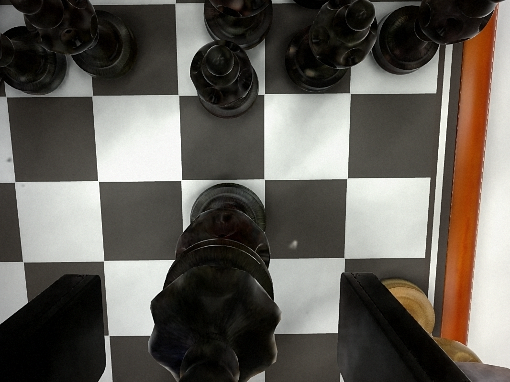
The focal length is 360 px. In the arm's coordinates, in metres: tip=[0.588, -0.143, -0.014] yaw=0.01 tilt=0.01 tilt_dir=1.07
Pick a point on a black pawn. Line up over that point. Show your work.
Black pawn: at (108, 50)
Spot straight below the gripper: (224, 263)
Error right in the picture ≈ -0.048 m
Error up in the picture ≈ 0.073 m
Picture right, in the arm's axes = (cos(yaw), sin(yaw)) = (cos(0.01), sin(0.01)) = (1.000, 0.010)
Picture up, in the arm's axes = (-sin(yaw), cos(yaw)) = (-0.010, 1.000)
Move = error right × picture right + error up × picture up = -0.048 × (1.000, 0.010) + 0.073 × (-0.010, 1.000) = (-0.049, 0.073) m
New position = tip + move = (0.588, -0.143) + (-0.049, 0.073) = (0.539, -0.070) m
Distance to move = √((-0.049)² + 0.073²) = 0.088 m
Already lined up (within 0.02 m)? 0.088 ≥ 0.02, so no
